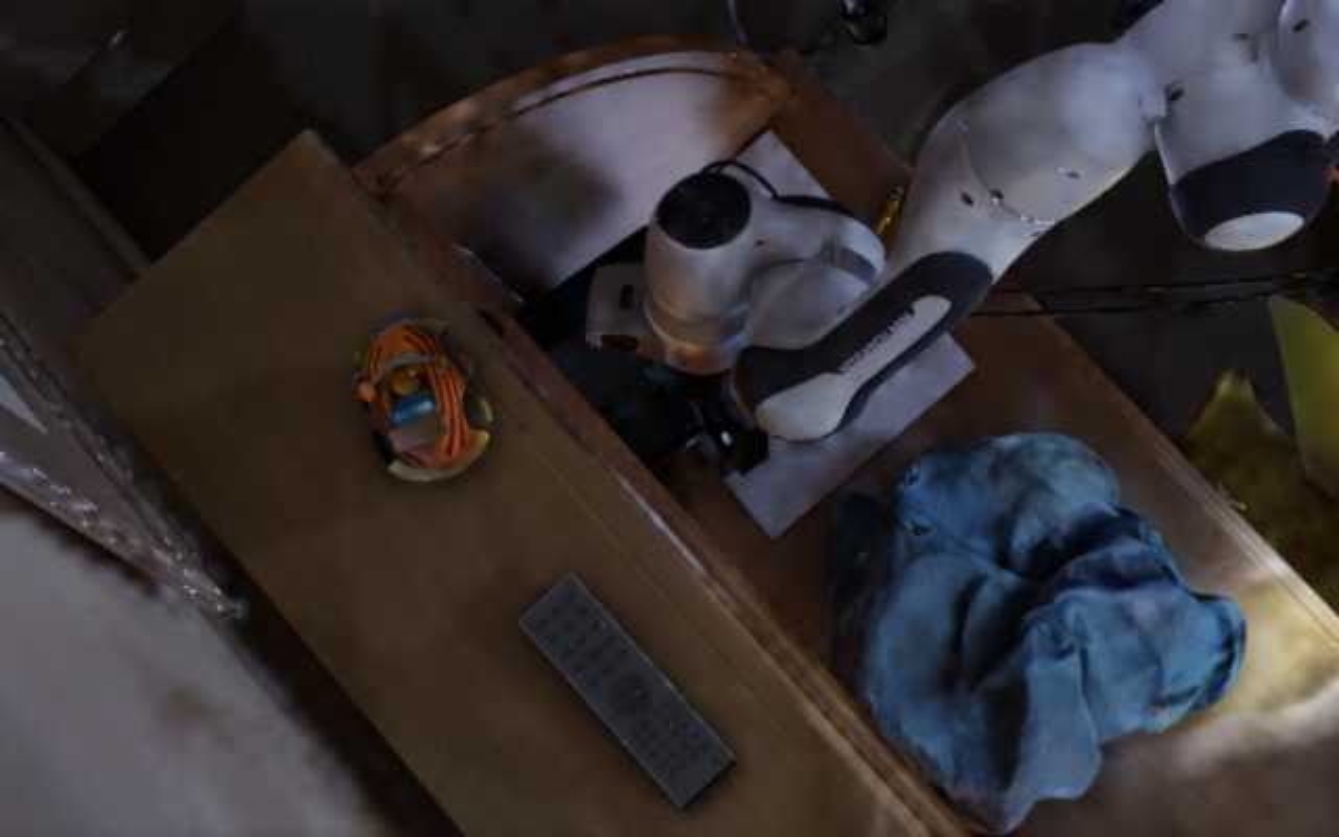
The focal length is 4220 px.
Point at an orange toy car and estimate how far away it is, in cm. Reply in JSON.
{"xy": [423, 423], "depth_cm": 297.7}
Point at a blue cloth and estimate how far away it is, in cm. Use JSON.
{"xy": [1091, 628], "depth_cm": 319.3}
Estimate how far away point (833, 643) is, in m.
3.296
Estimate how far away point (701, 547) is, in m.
3.024
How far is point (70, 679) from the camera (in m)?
2.421
